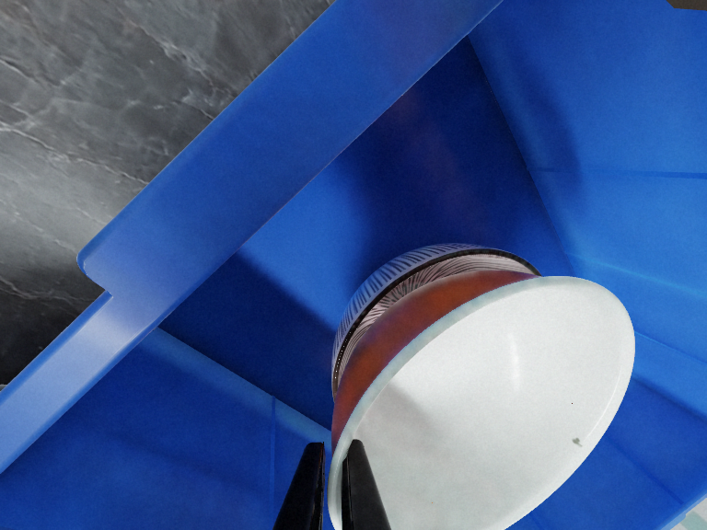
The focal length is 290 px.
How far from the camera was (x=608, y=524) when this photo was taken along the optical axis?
8.86 inches

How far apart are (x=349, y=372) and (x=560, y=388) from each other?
103 millimetres

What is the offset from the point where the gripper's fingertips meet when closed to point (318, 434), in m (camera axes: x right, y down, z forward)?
(-0.017, 0.054, 0.107)

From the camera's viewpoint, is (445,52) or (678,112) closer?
(445,52)

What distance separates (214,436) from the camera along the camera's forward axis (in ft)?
0.44

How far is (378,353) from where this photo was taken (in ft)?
0.27

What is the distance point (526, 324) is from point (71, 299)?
0.22 m

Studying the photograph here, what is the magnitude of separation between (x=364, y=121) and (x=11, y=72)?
151 millimetres

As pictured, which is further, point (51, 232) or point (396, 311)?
point (51, 232)

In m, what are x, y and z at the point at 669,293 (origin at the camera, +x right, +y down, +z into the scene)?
(0.174, 0.016, 0.162)

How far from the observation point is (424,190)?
16.4 cm

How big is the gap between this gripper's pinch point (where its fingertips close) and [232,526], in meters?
0.06

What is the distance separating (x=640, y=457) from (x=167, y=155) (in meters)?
0.39

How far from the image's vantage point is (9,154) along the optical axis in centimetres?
12.1

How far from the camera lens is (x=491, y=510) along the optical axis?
125 millimetres

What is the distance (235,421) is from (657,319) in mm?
258

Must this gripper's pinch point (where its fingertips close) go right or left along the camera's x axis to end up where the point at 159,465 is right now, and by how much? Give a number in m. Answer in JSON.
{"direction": "left", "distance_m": 0.065}

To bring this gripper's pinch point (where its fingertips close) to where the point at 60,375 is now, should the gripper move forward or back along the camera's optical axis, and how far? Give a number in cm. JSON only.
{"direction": "back", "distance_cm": 2.9}

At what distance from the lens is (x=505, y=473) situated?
133mm

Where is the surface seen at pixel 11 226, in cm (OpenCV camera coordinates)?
(-15.2, -1.7, 13.0)

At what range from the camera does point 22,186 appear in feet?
0.41

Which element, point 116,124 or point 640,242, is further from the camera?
point 640,242

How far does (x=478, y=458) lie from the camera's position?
140mm

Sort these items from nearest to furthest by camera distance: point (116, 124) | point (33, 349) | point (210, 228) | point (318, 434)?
1. point (210, 228)
2. point (116, 124)
3. point (33, 349)
4. point (318, 434)

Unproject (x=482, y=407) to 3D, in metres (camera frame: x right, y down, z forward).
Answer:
(0.065, 0.071, 0.147)

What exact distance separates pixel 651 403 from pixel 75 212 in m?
0.42

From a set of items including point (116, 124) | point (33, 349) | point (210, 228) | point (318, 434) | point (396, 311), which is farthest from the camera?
point (318, 434)
